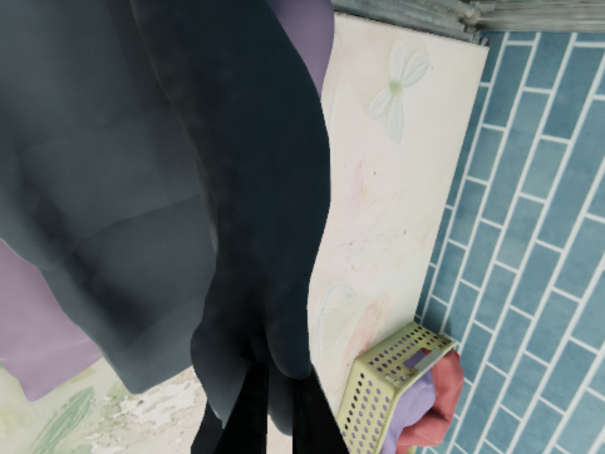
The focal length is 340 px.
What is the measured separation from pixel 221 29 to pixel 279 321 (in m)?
0.063

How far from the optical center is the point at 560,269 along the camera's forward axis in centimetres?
52.7

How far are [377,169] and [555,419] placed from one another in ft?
1.701

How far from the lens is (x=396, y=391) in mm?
523

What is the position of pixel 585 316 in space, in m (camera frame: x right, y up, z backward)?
(0.403, -0.120, -0.523)

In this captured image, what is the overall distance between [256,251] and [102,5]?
0.313 feet

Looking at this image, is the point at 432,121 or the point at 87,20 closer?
the point at 87,20

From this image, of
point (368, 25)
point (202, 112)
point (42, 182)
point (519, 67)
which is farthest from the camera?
point (519, 67)

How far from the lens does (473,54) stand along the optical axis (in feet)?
1.462

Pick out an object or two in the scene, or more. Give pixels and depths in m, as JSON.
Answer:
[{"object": "green plastic basket", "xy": [389, 390], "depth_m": 0.528}]

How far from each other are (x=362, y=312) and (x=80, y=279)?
43.2 cm

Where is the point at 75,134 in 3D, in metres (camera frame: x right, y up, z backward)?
(-0.083, 0.034, -0.117)

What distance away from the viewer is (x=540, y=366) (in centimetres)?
59.0

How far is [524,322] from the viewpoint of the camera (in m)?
0.588

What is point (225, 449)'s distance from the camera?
0.218ft

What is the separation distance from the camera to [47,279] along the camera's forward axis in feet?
0.475

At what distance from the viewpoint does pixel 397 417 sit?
0.554 metres

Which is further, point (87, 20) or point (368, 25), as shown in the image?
point (368, 25)
